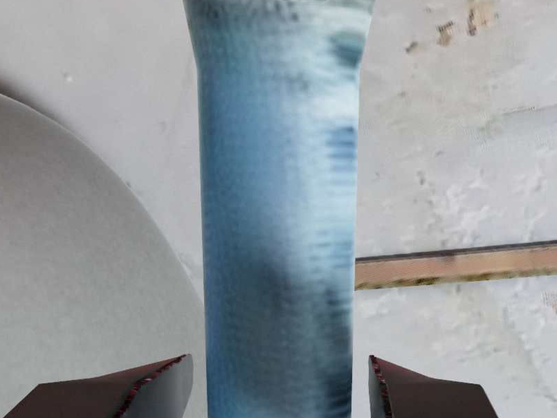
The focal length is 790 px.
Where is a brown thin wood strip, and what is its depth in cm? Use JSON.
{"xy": [369, 273], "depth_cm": 62.6}
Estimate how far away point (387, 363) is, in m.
0.112
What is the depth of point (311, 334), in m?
0.105
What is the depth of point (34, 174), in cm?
48.3
